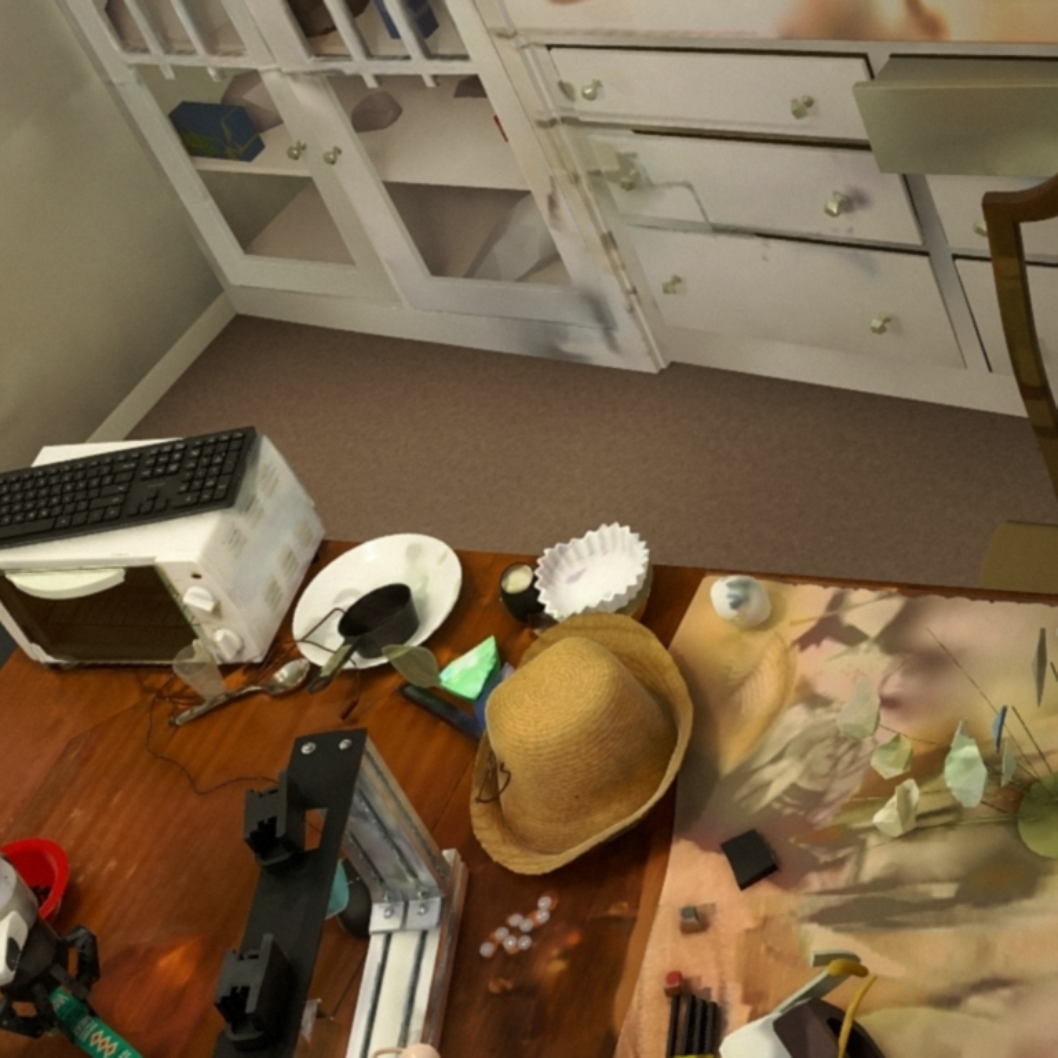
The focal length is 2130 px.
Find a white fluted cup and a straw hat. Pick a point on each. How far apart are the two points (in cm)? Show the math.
White fluted cup: pixel (605, 573), depth ~ 242.6 cm
Straw hat: pixel (566, 728), depth ~ 214.6 cm
Difference across the image ~ 16.6 cm
Depth difference = 242.6 - 214.6 = 28.0 cm
Distance = sqrt(difference across the image**2 + depth difference**2) = sqrt(16.6**2 + 28.0**2) = 32.6 cm
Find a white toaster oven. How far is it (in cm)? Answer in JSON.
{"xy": [207, 583], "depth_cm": 250.3}
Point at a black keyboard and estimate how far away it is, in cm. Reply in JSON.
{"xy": [156, 499], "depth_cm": 257.1}
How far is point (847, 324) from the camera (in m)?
3.54
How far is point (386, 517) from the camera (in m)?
3.99
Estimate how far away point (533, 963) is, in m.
2.12
